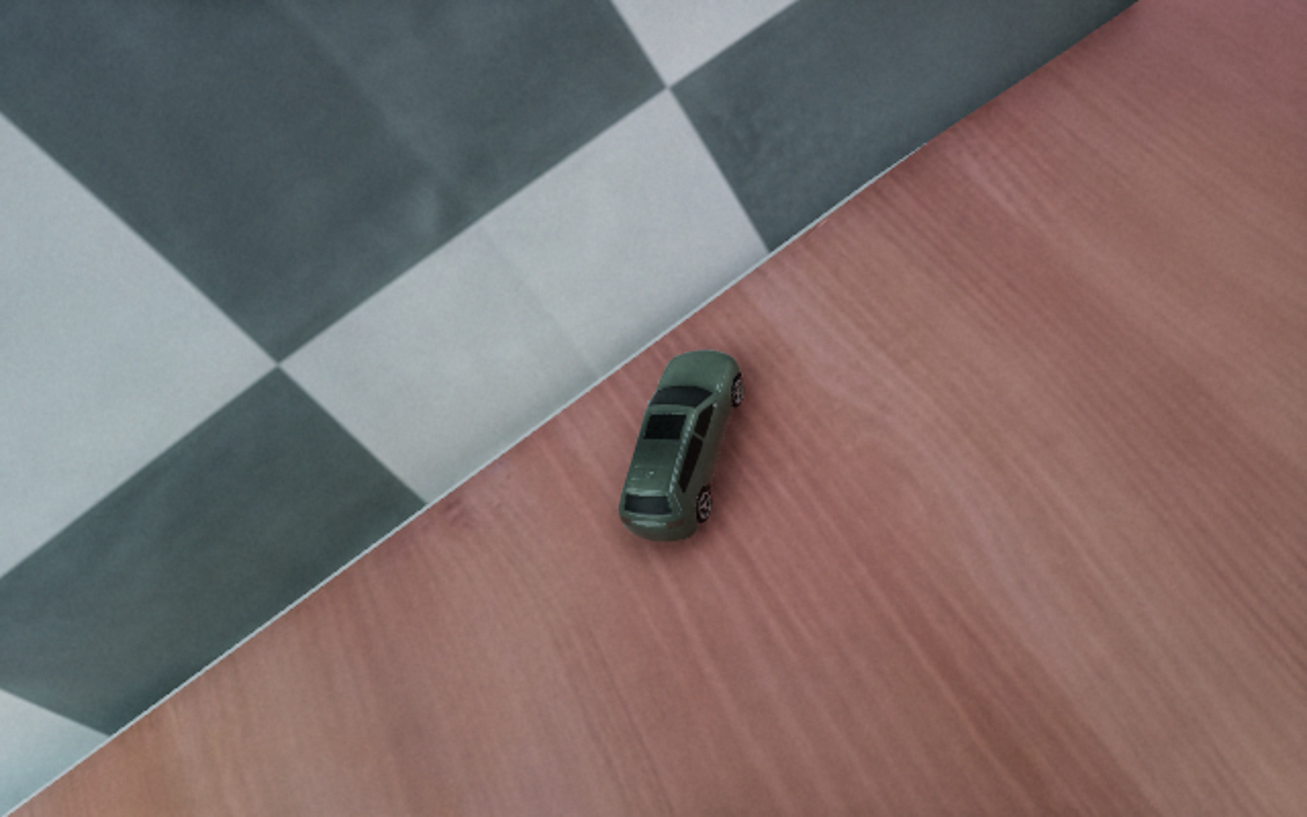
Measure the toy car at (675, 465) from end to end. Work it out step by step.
Physical size ~ 6.8 cm
Edge pixels: (654, 540), (709, 349)
Size in pixels = sqrt((709 - 654)**2 + (540 - 349)**2) = 199 px
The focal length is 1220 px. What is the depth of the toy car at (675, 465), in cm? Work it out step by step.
Depth = focal length * physical size / size in pixels = 1220 * 6.8 / 199 = 41.7 cm
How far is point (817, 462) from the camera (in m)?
0.380
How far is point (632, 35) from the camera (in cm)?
37.9
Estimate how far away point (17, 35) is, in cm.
32.6
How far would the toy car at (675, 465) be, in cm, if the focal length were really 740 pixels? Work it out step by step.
Depth = focal length * physical size / size in pixels = 740 * 6.8 / 199 = 25.3 cm
